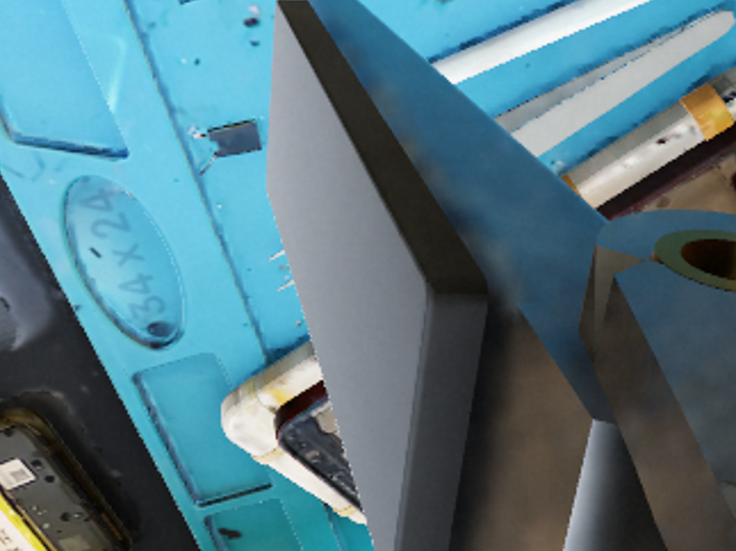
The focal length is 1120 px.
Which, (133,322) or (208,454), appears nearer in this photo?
(133,322)

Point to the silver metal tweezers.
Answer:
(593, 94)

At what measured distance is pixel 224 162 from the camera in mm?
268

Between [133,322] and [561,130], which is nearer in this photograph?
[561,130]

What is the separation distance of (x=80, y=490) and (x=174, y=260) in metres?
0.090

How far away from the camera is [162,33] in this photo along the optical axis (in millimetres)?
245

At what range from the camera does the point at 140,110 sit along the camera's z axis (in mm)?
253

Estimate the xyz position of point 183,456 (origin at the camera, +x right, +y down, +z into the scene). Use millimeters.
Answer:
(-55, 54, 330)

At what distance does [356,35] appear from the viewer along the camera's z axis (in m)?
0.095

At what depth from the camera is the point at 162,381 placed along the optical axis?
0.309 meters

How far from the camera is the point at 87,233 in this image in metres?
0.274

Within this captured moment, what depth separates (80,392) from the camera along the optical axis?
31.1 centimetres

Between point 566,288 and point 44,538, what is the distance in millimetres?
314

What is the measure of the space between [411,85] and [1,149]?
0.629ft

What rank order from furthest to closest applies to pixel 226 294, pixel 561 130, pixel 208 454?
1. pixel 208 454
2. pixel 226 294
3. pixel 561 130

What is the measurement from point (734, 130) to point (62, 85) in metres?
0.154

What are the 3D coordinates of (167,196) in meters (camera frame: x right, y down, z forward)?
(-0.049, -0.019, 0.269)

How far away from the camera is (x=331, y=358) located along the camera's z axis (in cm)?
8.1
